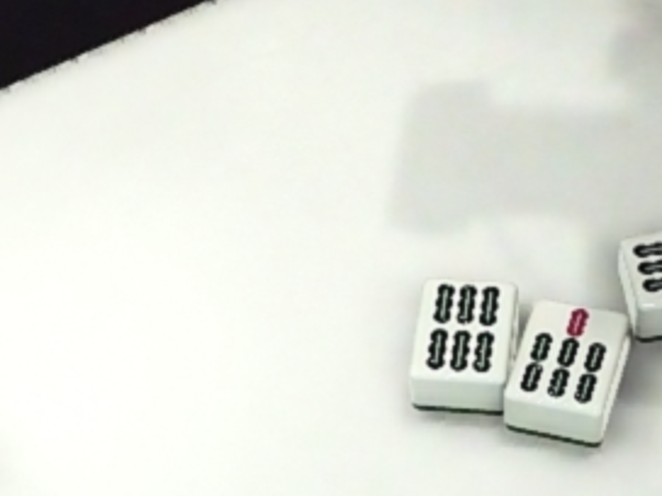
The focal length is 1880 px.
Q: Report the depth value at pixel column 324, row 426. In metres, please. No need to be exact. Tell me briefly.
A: About 0.66 metres.
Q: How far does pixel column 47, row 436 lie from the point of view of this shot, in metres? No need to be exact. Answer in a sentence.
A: I'd estimate 0.67 metres.
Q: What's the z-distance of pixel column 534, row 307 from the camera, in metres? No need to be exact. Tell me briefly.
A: Looks like 0.66 metres.
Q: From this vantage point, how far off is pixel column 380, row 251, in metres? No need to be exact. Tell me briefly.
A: Estimated at 0.71 metres.
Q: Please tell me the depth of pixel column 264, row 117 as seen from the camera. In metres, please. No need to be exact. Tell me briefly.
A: Somewhere near 0.76 metres.
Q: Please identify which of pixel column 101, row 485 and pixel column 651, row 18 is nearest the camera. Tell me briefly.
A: Pixel column 101, row 485.
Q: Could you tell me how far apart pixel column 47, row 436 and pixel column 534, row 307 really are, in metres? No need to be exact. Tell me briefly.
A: Somewhere around 0.18 metres.
